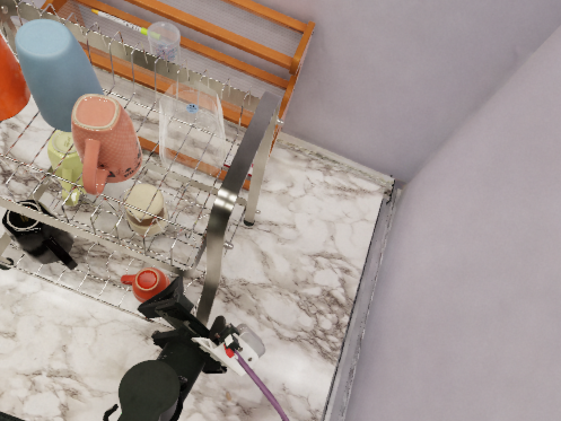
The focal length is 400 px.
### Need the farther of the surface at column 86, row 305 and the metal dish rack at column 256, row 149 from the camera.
the surface at column 86, row 305

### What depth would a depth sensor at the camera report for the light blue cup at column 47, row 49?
40.9 cm

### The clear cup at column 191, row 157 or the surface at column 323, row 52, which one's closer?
the clear cup at column 191, row 157

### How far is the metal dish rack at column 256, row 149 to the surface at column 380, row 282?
54.6 cm

